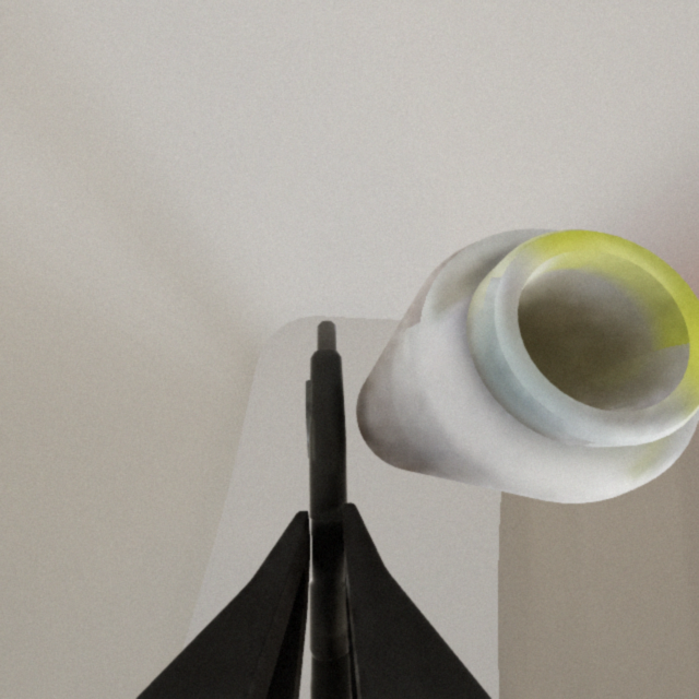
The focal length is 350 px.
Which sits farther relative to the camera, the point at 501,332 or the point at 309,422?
the point at 309,422

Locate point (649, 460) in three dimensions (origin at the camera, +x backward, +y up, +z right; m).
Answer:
(-0.041, -0.013, 0.035)

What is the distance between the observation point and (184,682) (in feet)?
0.160

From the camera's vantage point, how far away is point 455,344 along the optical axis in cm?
4.4

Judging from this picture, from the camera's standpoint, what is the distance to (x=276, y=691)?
7.7cm

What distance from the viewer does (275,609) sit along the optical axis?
0.063 m

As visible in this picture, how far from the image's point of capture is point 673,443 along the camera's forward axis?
0.138ft

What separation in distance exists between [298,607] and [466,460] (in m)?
0.073

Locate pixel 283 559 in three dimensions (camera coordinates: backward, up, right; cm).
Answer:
(-7.8, -4.7, -1.5)

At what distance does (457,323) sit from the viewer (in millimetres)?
45

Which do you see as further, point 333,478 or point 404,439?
point 333,478

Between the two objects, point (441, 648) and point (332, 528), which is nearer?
point (441, 648)

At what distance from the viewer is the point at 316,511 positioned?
10.5cm

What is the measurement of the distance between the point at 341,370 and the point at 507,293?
0.082m

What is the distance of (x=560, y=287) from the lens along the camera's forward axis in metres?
0.050

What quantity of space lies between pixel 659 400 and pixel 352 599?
5.5cm
